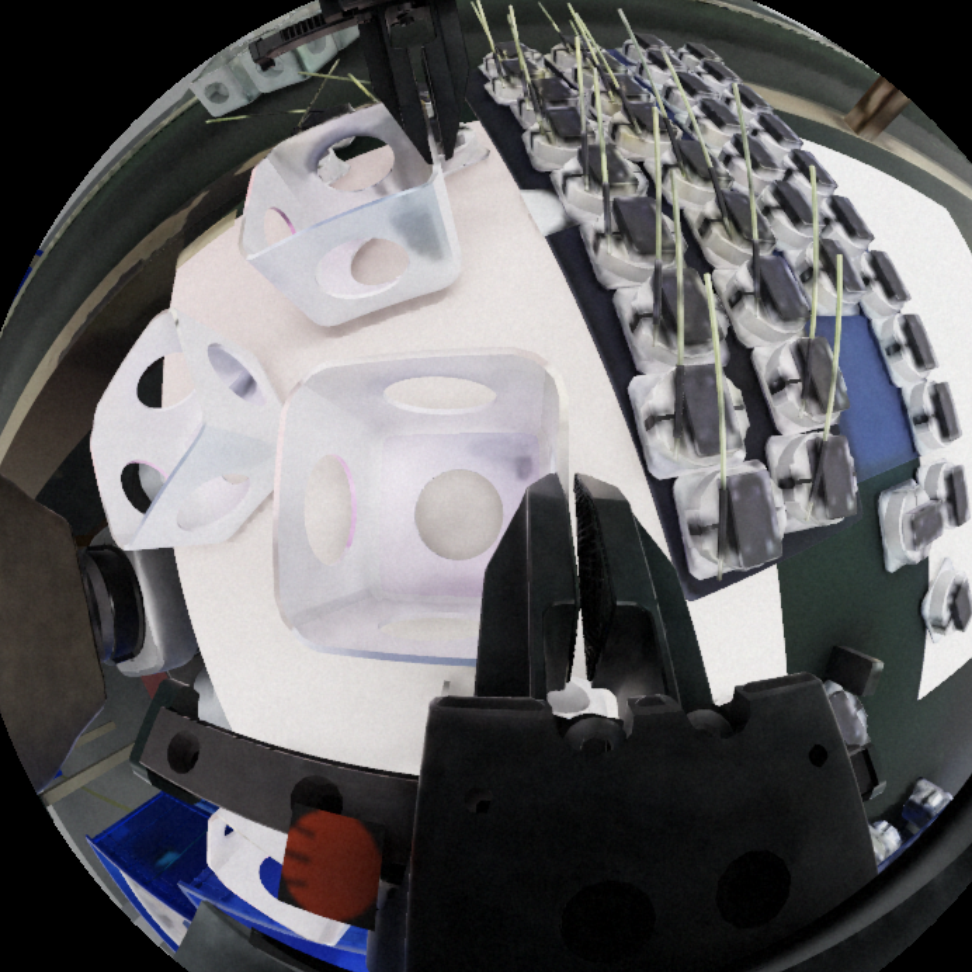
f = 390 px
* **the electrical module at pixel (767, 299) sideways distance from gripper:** 10.5 cm right
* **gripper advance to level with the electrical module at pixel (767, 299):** 9.1 cm
